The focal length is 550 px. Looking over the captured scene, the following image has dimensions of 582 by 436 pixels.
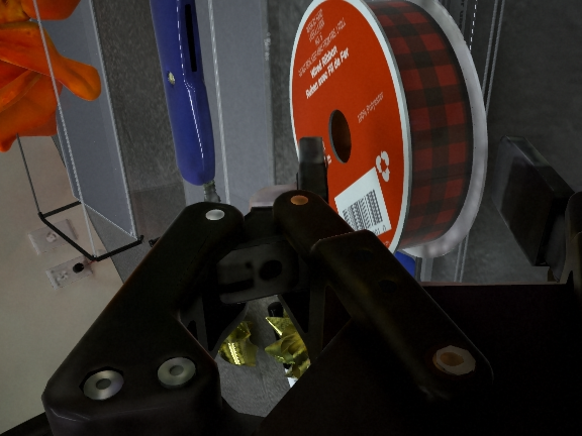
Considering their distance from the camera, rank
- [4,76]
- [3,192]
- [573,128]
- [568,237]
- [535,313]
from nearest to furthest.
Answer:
1. [535,313]
2. [568,237]
3. [573,128]
4. [4,76]
5. [3,192]

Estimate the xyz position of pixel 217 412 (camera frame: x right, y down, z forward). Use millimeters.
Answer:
(-11, 29, 82)

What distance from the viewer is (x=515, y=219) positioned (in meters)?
0.152

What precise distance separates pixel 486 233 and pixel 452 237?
0.052 m

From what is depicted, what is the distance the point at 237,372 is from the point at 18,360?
52.86 inches

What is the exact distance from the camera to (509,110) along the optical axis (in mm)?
204

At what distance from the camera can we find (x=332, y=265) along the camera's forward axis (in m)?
0.096

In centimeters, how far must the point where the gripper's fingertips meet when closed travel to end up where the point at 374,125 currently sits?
1.5

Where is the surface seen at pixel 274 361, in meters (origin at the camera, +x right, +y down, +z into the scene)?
(-0.012, 0.105, 0.404)

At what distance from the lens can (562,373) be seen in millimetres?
80

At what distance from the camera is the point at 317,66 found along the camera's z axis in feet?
0.675

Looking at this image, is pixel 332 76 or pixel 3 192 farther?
pixel 3 192

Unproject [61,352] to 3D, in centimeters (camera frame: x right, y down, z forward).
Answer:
(-66.4, 39.0, 162.2)

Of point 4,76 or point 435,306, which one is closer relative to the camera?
point 435,306

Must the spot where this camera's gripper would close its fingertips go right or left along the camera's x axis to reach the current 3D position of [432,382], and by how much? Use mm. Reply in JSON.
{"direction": "left", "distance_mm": 18}

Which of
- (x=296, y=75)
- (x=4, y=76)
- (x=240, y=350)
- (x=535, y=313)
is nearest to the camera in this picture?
(x=535, y=313)

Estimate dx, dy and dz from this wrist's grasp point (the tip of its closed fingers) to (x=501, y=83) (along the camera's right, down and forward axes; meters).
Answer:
(0.042, -0.033, 0.033)

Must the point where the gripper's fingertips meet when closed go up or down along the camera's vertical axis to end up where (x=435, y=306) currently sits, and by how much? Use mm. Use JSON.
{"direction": "down", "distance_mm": 31}

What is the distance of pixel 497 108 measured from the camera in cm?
20.8

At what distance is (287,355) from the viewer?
338 mm

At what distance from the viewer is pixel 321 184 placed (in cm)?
13.5

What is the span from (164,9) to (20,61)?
0.070 metres

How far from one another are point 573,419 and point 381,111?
110 millimetres

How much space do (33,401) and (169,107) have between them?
5.064ft

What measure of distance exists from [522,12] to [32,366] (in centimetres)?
167.5

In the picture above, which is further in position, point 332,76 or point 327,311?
point 332,76

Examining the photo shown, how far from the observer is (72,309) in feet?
5.473
